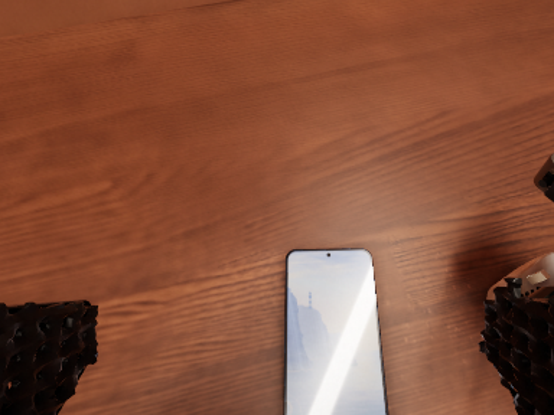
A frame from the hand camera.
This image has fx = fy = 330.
Sideways, where's the phone at pixel <333, 323> compared to the fingertips? [centimeters] A rough figure will do. Tell me briefly.

Close to 3 cm right.

Robot, how far are your fingertips from point <225, 192>? [centimeters] A rough figure will do. Tell me briefly.

Estimated at 26 cm.

fingertips to the phone at pixel <333, 323>, forward component along the approach axis only? [centimeters] A rough figure will do. Tell me briefly.

About 17 cm along the axis.

What distance separates point <303, 294> from the camera? [centimeters] A rough figure will do. Tell me briefly.

That's 28 cm.

Forward gap along the gripper's axis between gripper tips and point <78, 84>? [centimeters] A rough figure will do. Tell me briefly.

That'd be 33 cm.

Is the target, point <78, 84>, left or right of where the fingers are? Tell me briefly.

Left, as far as I can tell.

Does the hand's line of travel pass point <303, 294> at a distance of 4 cm or less? (yes/no)

No

